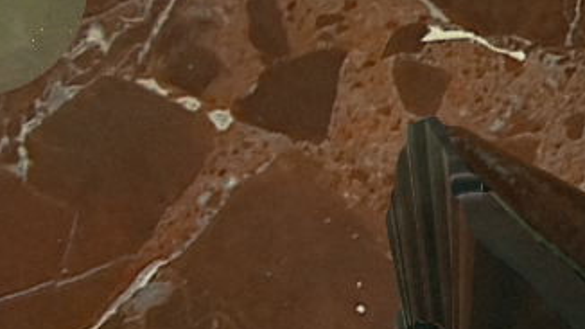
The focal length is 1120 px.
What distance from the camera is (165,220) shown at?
0.967 feet

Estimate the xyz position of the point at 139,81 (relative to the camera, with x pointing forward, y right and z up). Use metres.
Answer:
(0.298, -0.041, 0.022)

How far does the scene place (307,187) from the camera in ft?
0.970

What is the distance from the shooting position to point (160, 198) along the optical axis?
29.5 centimetres

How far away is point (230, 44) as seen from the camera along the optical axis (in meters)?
0.299

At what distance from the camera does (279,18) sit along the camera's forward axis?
30.0 centimetres

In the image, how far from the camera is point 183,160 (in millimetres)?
296

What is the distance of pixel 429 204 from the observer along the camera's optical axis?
71 millimetres

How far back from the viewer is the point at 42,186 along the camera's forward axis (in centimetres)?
29.6

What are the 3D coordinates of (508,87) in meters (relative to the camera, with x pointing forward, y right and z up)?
(0.298, 0.057, 0.020)

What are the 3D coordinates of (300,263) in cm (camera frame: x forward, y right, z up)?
(29.4, 0.2, -2.6)

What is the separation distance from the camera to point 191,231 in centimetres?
29.5
